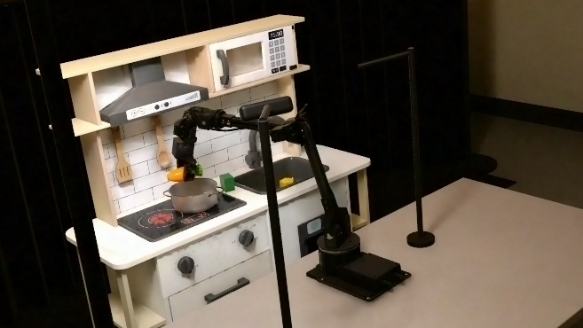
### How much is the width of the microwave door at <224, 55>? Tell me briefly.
0.12 m wide.

